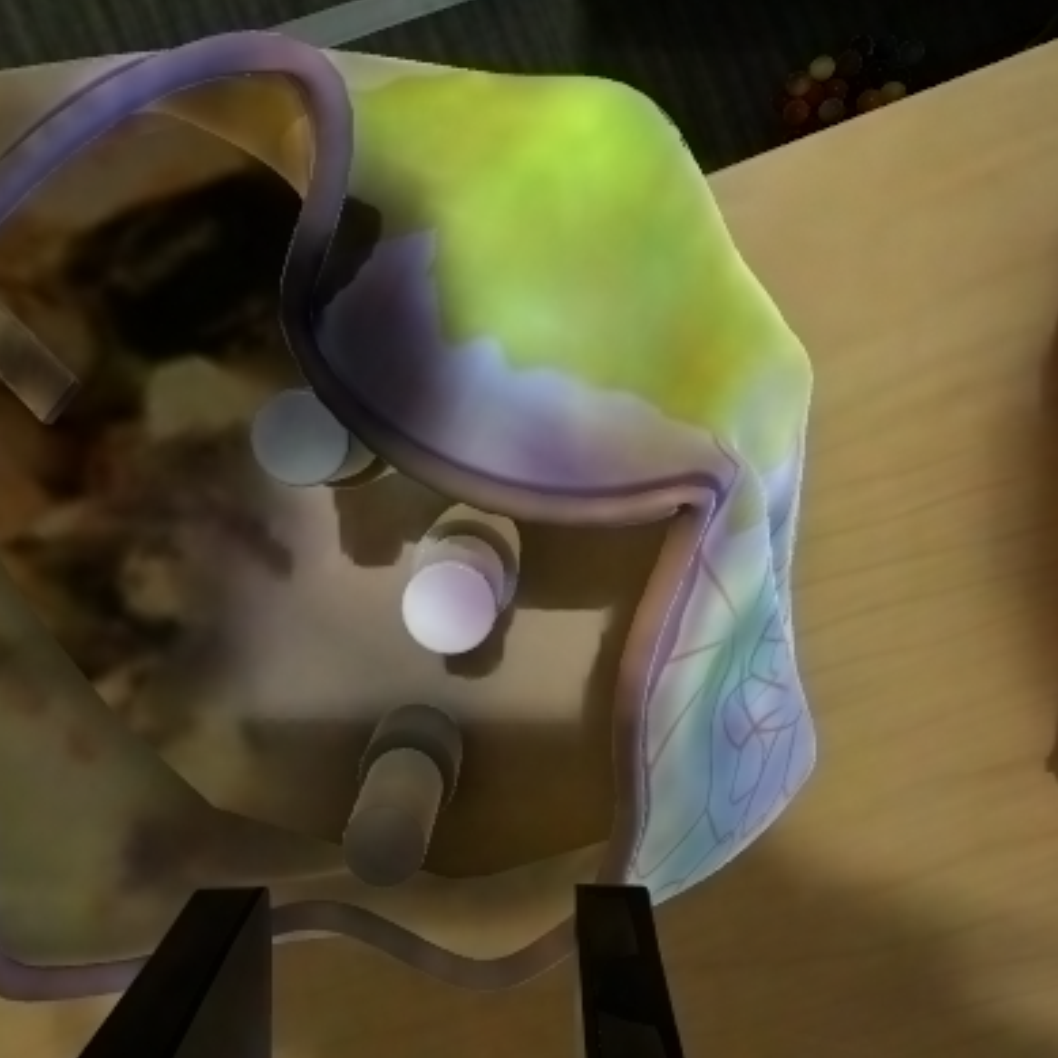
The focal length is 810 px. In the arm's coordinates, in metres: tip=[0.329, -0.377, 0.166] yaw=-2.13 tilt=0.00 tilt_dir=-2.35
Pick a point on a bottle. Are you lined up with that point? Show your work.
Bottle: pixel (409, 773)
Going straight down, the gripper lands at: (479, 673)
Error right in the picture ≈ -0.012 m
Error up in the picture ≈ -0.010 m
Picture right, in the arm's axes = (cos(yaw), sin(yaw)) = (cos(-2.13), sin(-2.13)) = (-0.531, -0.848)
Picture up, in the arm's axes = (-sin(yaw), cos(yaw)) = (0.848, -0.531)
Move = error right × picture right + error up × picture up = -0.012 × (-0.531, -0.848) + (-0.010) × (0.848, -0.531) = (-0.002, 0.015) m
Goal = tip + move = (0.329, -0.377) + (-0.002, 0.015) = (0.327, -0.362) m
Length of the move = √((-0.002)² + 0.015²) = 0.015 m
Lined up (within 0.02 m)? 0.015 < 0.02, so yes
